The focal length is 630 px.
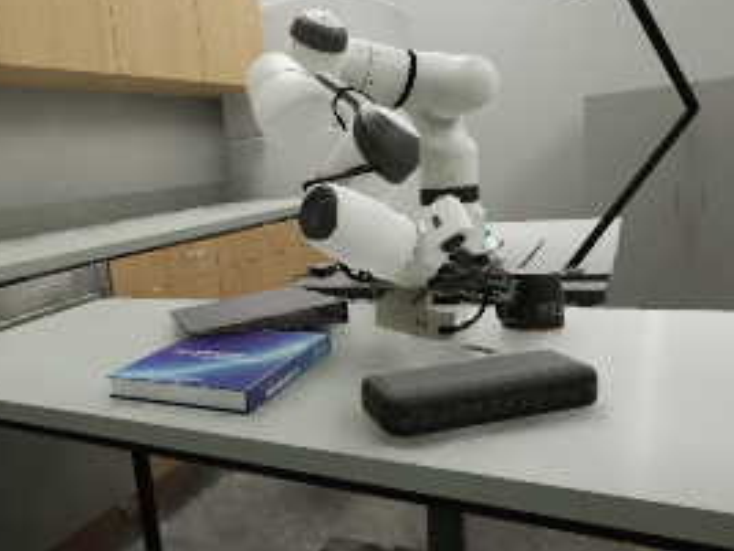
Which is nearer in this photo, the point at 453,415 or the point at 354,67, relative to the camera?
the point at 453,415

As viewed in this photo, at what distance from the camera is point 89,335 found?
1.100 metres

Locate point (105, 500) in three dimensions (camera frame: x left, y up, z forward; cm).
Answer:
(70.2, -60.4, 158.7)

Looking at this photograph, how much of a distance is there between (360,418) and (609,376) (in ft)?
0.981

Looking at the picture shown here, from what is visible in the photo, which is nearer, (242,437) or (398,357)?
(242,437)

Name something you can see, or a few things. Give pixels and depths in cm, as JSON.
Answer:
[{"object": "black zippered case", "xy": [466, 401], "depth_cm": 63.2}, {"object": "dark blue binder", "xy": [234, 322], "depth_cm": 94.5}]

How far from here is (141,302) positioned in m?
1.368

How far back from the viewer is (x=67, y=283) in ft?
4.810

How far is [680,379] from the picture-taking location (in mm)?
762

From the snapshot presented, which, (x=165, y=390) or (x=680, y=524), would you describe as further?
(x=165, y=390)

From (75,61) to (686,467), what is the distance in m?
1.926

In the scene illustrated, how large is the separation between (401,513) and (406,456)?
1.344 m

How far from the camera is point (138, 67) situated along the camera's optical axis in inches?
82.93

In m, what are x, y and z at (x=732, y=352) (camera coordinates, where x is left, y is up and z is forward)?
(-0.432, -0.094, 0.846)

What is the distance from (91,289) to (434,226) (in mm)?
1080

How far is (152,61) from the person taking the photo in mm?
2168

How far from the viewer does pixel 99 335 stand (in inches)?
43.12

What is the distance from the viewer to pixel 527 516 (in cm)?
60.4
